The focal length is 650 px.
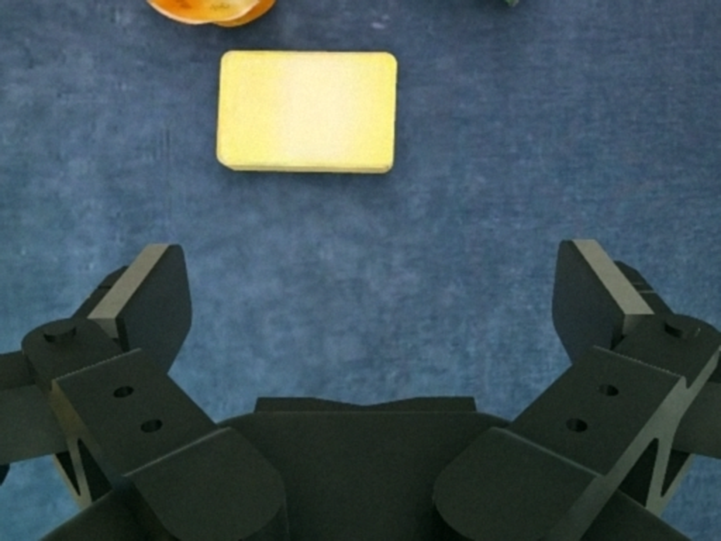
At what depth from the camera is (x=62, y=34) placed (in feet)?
1.467

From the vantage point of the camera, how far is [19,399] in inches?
4.06

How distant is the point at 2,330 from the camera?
444 millimetres

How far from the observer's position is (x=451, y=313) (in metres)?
0.431

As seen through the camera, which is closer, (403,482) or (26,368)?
(403,482)

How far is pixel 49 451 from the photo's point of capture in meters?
0.108

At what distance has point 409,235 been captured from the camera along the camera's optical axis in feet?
1.423

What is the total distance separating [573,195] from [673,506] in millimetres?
213

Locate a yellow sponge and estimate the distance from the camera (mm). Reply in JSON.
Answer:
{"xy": [256, 116], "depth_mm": 409}

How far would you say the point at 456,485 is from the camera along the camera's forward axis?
0.209 feet

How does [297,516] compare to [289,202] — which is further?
[289,202]

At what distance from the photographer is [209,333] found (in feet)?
1.438

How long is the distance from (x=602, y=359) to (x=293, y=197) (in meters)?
0.364

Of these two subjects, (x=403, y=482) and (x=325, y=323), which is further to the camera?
(x=325, y=323)

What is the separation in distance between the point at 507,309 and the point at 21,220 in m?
0.336

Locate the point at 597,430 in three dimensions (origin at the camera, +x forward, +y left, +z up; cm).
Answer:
(7.5, -2.7, -1.8)

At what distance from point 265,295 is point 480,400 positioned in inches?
6.29

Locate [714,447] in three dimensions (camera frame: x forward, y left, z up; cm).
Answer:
(10.4, -5.7, -2.8)
